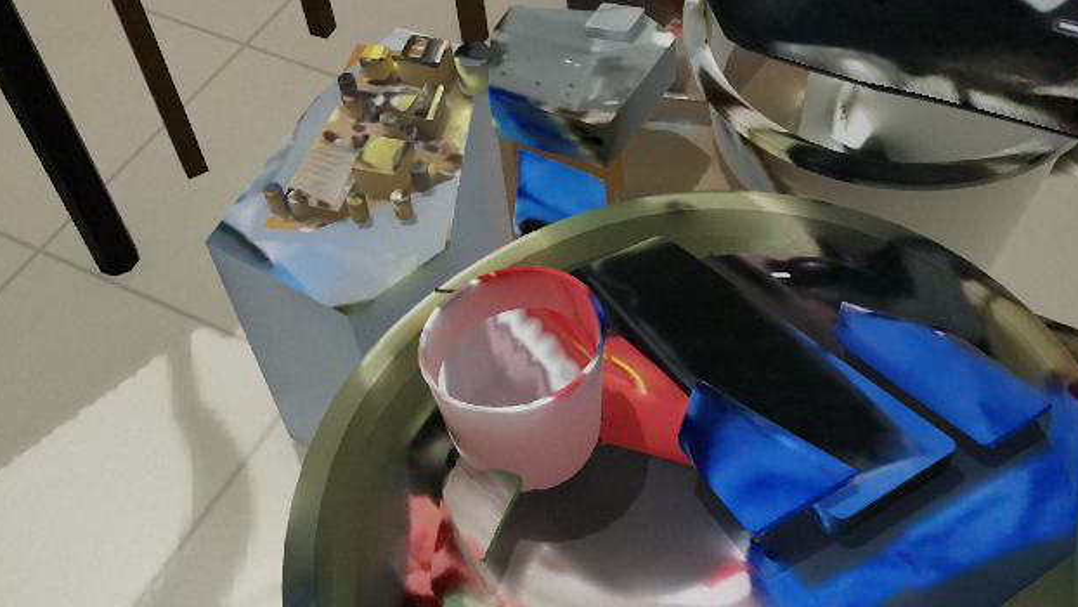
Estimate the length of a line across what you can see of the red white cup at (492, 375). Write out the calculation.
Real size ≈ 9.7 cm
Opposite edges: (421, 371), (602, 382)
Apparent size = sqrt((602 - 421)^2 + (382 - 371)^2) = 181 px
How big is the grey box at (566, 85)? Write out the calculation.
Real size ≈ 14.7 cm
Opposite edges: (459, 85), (670, 85)
Apparent size = 670 - 459 = 211 px
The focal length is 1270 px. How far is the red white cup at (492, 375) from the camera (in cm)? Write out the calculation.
Depth = focal length * real size / apparent size = 1270 * 9.7 / 181 = 68.1 cm
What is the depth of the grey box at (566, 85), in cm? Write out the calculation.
Depth = focal length * real size / apparent size = 1270 * 14.7 / 211 = 88.5 cm
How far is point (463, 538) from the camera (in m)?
0.666
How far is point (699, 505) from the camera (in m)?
0.705
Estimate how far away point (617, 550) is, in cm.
68.7
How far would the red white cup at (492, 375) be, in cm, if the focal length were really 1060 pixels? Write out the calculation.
Depth = focal length * real size / apparent size = 1060 * 9.7 / 181 = 56.8 cm
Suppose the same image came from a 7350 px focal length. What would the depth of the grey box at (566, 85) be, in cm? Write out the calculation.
Depth = focal length * real size / apparent size = 7350 * 14.7 / 211 = 512.1 cm
